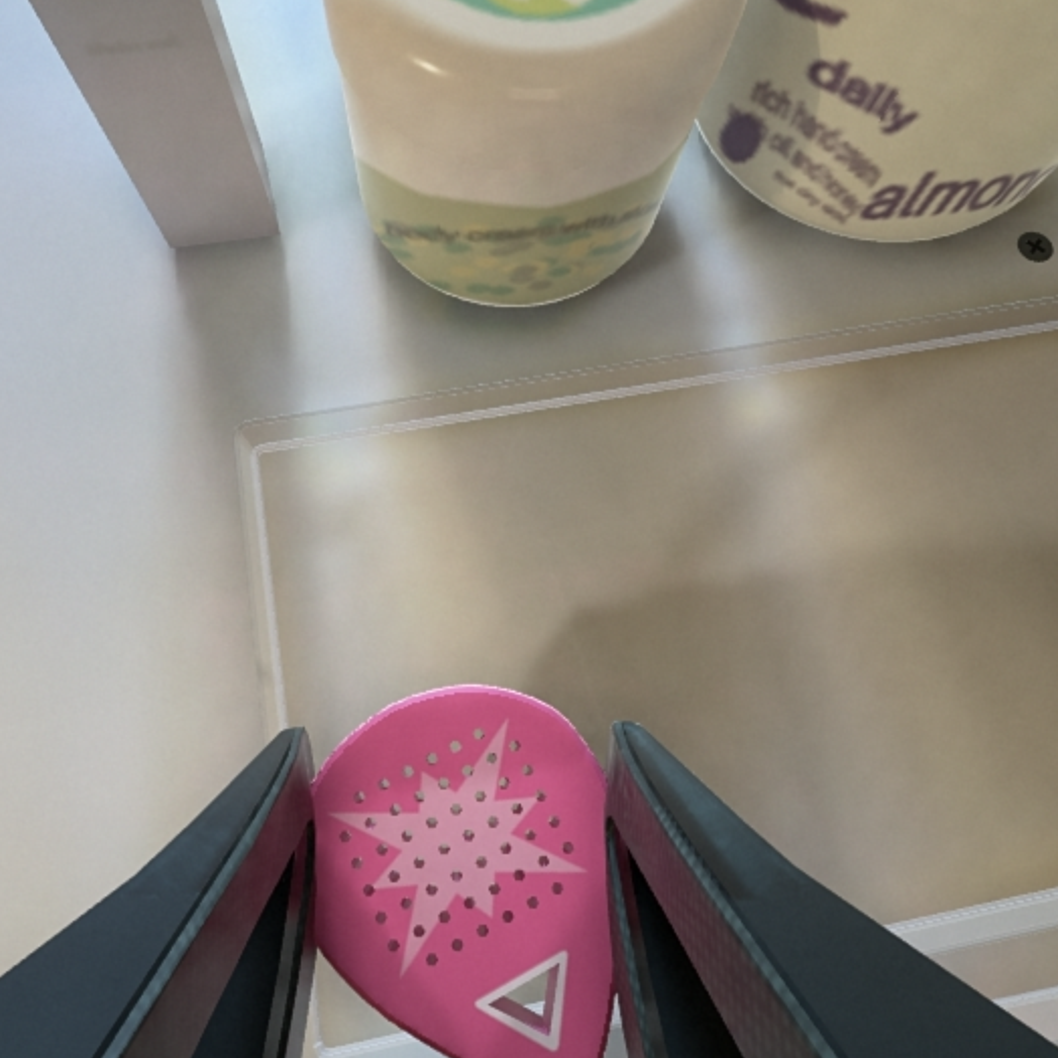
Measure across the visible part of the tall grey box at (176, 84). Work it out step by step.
Real span: about 2.9 cm
Edge pixels: (101, 128), (233, 52)
Span in the image = sqrt((233 - 101)^2 + (128 - 52)^2) = 152 px
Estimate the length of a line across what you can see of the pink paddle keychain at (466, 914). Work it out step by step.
Real span: about 3.7 cm
Edge pixels: (315, 924), (607, 905)
Span in the image = sqrt((607 - 315)^2 + (924 - 905)^2) = 293 px
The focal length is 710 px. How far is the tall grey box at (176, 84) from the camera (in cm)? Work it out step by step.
Distance = focal length * real span / span in the image = 710 * 2.9 / 152 = 13.5 cm
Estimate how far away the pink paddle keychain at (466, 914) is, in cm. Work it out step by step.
Distance = focal length * real span / span in the image = 710 * 3.7 / 293 = 9.0 cm
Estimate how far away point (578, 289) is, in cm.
15.2
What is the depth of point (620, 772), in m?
0.087
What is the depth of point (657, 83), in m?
0.106
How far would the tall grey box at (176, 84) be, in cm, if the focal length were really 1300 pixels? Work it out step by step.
Distance = focal length * real span / span in the image = 1300 * 2.9 / 152 = 24.8 cm
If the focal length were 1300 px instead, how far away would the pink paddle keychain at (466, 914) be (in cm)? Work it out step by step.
Distance = focal length * real span / span in the image = 1300 * 3.7 / 293 = 16.4 cm
